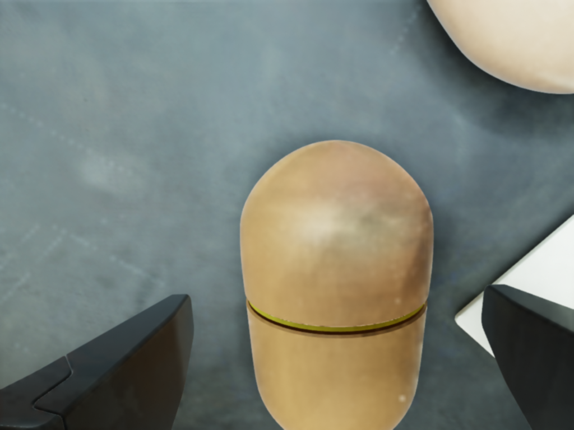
**Question:** you're the gripper. is the spot at (306, 68) less than 14 centimetres from your fingertips?
**Answer:** yes

**Question:** To line the hand up with the spot at (21, 368), how far left or right, and how far up or down? Give it in centimeters.
**Answer:** left 9.4 centimetres, down 3.6 centimetres

**Question:** How far is the spot at (195, 402) from me, looking through this camera? Give it in centimeters.
**Answer:** 15.3 centimetres

**Question:** Tell me if the spot at (195, 402) is further right than the fingers.
**Answer:** no

**Question:** Determine the axial distance between the fingertips and the spot at (21, 368). Give it in centimeters.
**Answer:** 2.8 centimetres

